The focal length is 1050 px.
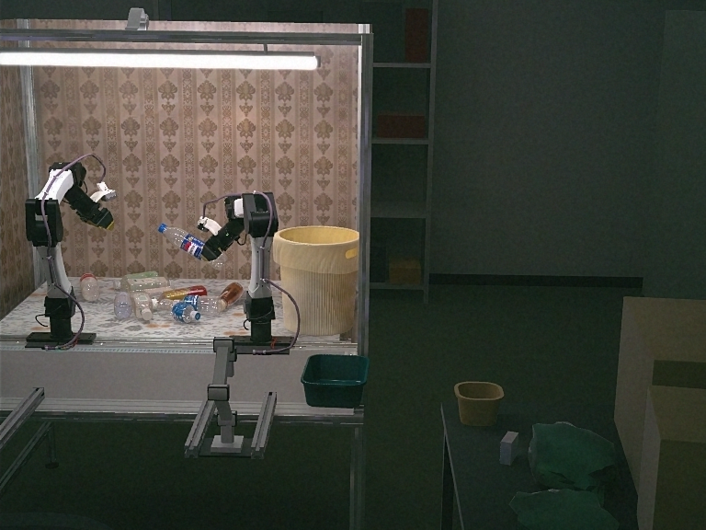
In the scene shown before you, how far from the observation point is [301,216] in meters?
3.892

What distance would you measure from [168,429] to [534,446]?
96.24 inches

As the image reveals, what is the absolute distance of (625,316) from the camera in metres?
2.560

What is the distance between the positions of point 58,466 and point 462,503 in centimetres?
237.3

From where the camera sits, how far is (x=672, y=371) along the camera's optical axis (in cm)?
214.7

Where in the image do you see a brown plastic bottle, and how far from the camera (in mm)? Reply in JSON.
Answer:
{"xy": [232, 291], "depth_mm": 3572}

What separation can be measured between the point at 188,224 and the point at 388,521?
130.6 centimetres

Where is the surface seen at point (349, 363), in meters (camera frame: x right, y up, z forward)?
(-0.009, -0.271, 2.874)

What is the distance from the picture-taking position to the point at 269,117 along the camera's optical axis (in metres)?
3.800

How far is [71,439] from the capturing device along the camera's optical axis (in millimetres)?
4382

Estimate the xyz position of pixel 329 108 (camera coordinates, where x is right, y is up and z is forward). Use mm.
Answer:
(-85, 567, 3786)

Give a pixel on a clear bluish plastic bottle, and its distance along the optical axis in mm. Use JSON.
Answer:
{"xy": [122, 304], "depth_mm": 3395}

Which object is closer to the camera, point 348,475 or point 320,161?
point 320,161

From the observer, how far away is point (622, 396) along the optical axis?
8.363 ft

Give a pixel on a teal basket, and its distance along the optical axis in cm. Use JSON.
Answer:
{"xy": [345, 379], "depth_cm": 287.9}

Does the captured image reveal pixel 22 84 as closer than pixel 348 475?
Yes

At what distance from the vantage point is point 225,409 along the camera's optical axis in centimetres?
234.1

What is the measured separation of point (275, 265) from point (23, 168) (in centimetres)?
97.6

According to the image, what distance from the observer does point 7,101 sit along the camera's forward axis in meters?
3.608

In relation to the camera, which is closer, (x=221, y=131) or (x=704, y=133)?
(x=704, y=133)
